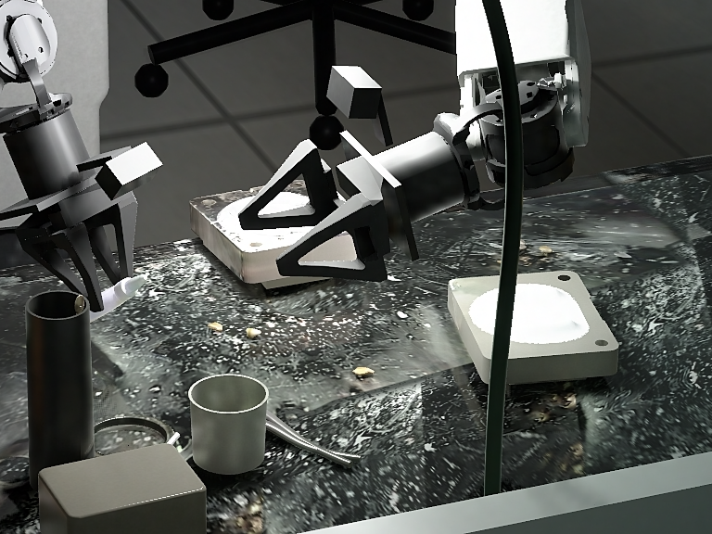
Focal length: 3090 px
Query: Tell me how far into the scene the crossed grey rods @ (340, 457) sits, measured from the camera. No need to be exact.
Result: 2.3 m
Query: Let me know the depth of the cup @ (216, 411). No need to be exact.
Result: 2.3 m
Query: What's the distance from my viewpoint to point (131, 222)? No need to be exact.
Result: 2.4 m
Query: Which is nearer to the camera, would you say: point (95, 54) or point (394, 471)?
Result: Point (394, 471)
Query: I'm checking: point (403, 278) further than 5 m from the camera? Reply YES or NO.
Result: NO
